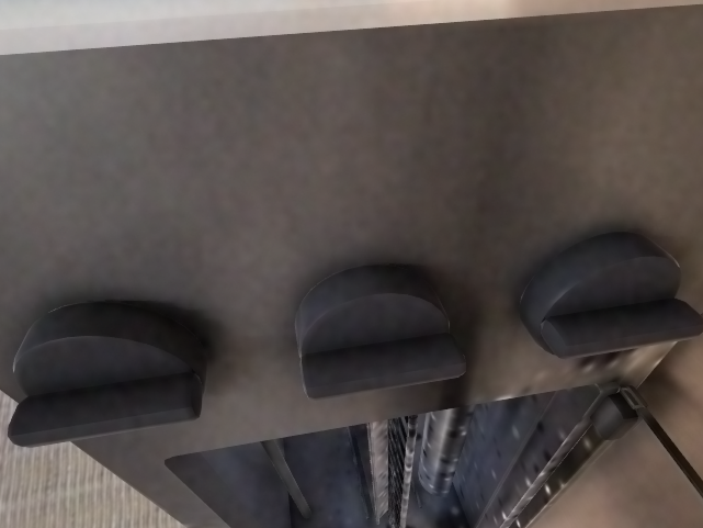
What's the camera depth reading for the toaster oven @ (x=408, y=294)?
around 7.7 cm
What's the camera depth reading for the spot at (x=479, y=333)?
around 10.3 cm
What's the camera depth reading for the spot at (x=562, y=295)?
around 8.3 cm
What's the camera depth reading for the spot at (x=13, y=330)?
around 8.4 cm
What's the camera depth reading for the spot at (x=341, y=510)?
around 35.1 cm
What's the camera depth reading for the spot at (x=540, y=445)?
around 17.4 cm
